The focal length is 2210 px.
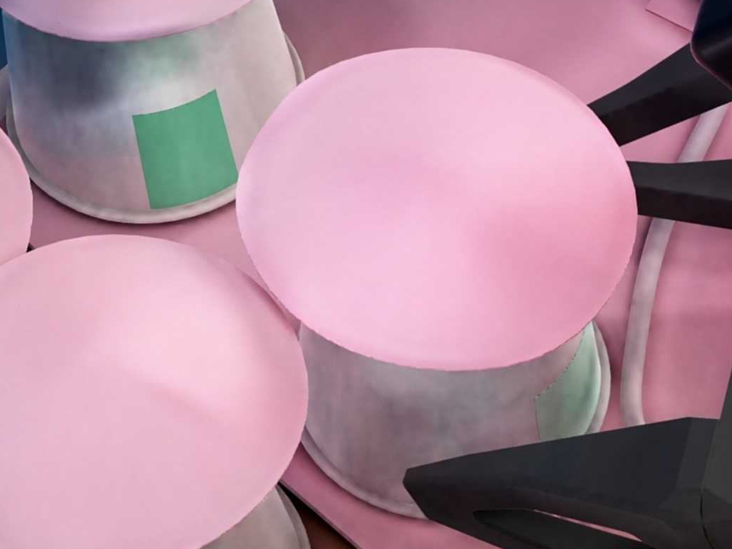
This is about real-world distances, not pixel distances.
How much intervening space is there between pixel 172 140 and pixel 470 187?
0.102m

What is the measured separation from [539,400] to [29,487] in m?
0.111

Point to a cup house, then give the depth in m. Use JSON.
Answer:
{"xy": [134, 448], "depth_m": 0.393}

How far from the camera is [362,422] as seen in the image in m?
0.452

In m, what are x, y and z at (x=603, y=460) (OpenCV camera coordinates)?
(0.042, 0.033, 0.392)

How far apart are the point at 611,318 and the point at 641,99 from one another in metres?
0.061

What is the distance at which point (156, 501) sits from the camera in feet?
1.284

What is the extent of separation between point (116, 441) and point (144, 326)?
24mm

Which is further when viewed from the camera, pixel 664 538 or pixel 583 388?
pixel 583 388

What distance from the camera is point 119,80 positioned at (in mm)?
479

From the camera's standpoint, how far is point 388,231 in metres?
0.414

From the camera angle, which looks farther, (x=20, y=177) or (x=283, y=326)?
(x=20, y=177)

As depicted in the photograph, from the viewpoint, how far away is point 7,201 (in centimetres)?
43.8

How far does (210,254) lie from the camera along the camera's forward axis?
16.77 inches

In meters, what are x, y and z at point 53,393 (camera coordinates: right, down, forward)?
(-0.056, 0.021, 0.397)

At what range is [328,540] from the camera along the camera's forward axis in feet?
1.548

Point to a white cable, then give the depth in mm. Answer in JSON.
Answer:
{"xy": [643, 319], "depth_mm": 487}

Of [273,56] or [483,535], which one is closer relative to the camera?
[483,535]

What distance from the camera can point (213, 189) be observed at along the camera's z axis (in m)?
0.511
